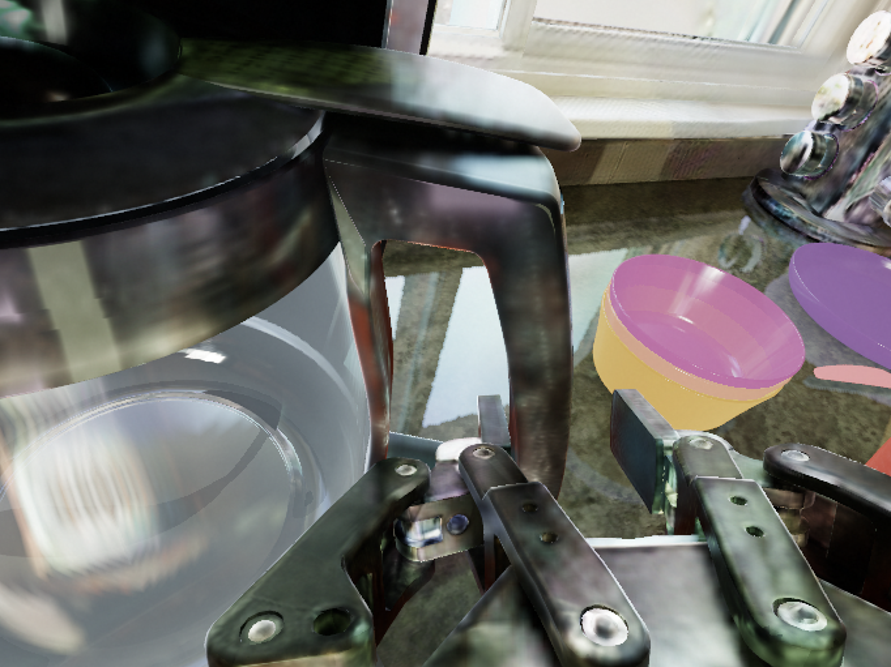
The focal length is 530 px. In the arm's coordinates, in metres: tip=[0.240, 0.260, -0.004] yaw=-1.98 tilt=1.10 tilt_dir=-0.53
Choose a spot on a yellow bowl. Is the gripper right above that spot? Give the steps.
Yellow bowl: pixel (703, 388)
Going straight down, the gripper lands at: (507, 507)
Offset right in the picture: about 0.123 m
Offset up in the picture: about 0.087 m
Picture right, in the arm's axes = (cos(yaw), sin(yaw)) = (cos(-1.98), sin(-1.98)) = (-0.398, -0.917)
Picture up, in the arm's axes = (-sin(yaw), cos(yaw)) = (0.917, -0.398)
Move = offset right * picture right + offset up * picture up = 0.123 * (-0.398, -0.917) + 0.087 * (0.917, -0.398) = (0.031, -0.147) m
New position = tip + move = (0.240, 0.260) + (0.031, -0.147) = (0.271, 0.113) m
Length of the move = sqrt(0.031^2 + (-0.147)^2) = 0.150 m
Lined up (within 0.02 m)? 0.150 >= 0.02, so no
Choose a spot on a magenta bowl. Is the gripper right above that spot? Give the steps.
Magenta bowl: pixel (698, 311)
Going straight down, the gripper lands at: (507, 507)
Offset right in the picture: about 0.168 m
Offset up in the picture: about 0.185 m
Picture right, in the arm's axes = (cos(yaw), sin(yaw)) = (cos(-1.98), sin(-1.98)) = (-0.398, -0.917)
Picture up, in the arm's axes = (-sin(yaw), cos(yaw)) = (0.917, -0.398)
Move = offset right * picture right + offset up * picture up = 0.168 * (-0.398, -0.917) + 0.185 * (0.917, -0.398) = (0.103, -0.228) m
New position = tip + move = (0.240, 0.260) + (0.103, -0.228) = (0.343, 0.032) m
Length of the move = sqrt(0.103^2 + (-0.228)^2) = 0.250 m
Lined up (within 0.02 m)? 0.250 >= 0.02, so no
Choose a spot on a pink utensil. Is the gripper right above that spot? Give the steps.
Pink utensil: pixel (886, 377)
Going straight down, the gripper lands at: (507, 507)
Offset right in the picture: about 0.342 m
Offset up in the picture: about 0.173 m
Picture right, in the arm's axes = (cos(yaw), sin(yaw)) = (cos(-1.98), sin(-1.98)) = (-0.398, -0.917)
Picture up, in the arm's axes = (-sin(yaw), cos(yaw)) = (0.917, -0.398)
Move = offset right * picture right + offset up * picture up = 0.342 * (-0.398, -0.917) + 0.173 * (0.917, -0.398) = (0.023, -0.382) m
New position = tip + move = (0.240, 0.260) + (0.023, -0.382) = (0.263, -0.122) m
Length of the move = sqrt(0.023^2 + (-0.382)^2) = 0.383 m
Lined up (within 0.02 m)? 0.383 >= 0.02, so no
